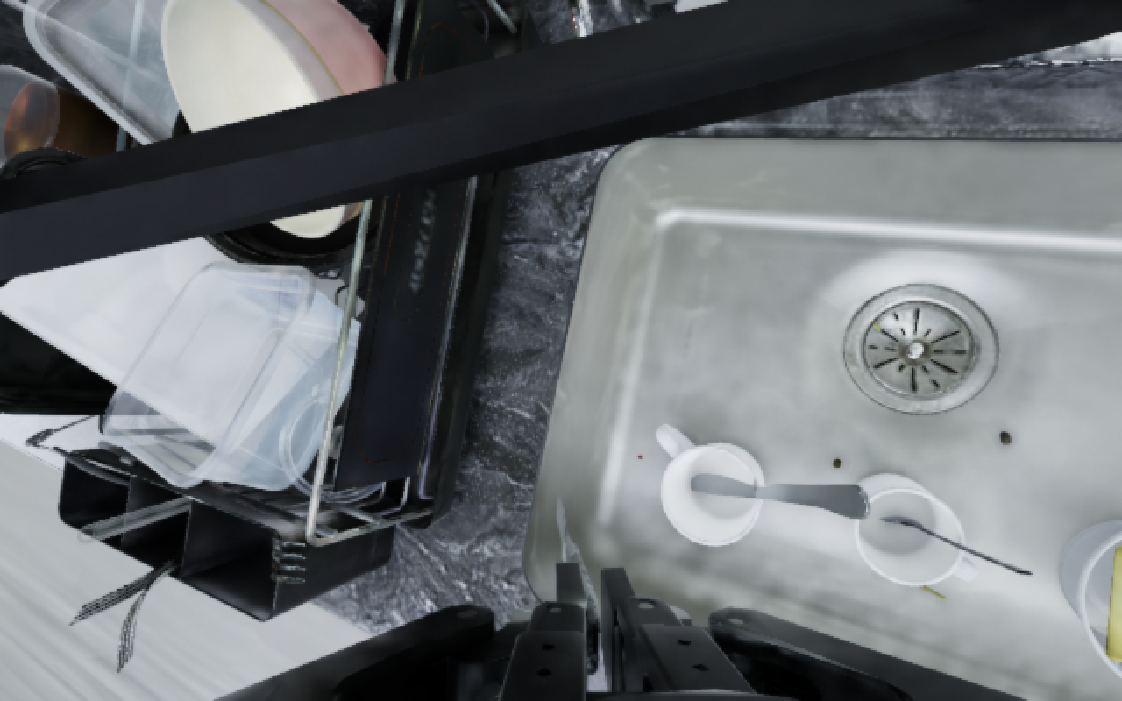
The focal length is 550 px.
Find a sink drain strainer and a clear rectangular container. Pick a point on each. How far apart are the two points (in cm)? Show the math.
Sink drain strainer: at (924, 344), depth ≈ 49.1 cm
Clear rectangular container: at (190, 419), depth ≈ 42.0 cm
Gap across the image ≈ 61.5 cm
Depth gap = 49.1 − 42.0 = 7.1 cm
Total distance = √(gap across the image² + depth gap²) = √(61.5² + 7.1²) = 61.9 cm
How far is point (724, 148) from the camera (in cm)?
42.9
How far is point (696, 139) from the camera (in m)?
0.424
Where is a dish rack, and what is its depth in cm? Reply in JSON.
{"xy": [435, 249], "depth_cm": 39.2}
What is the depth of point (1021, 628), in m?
0.422
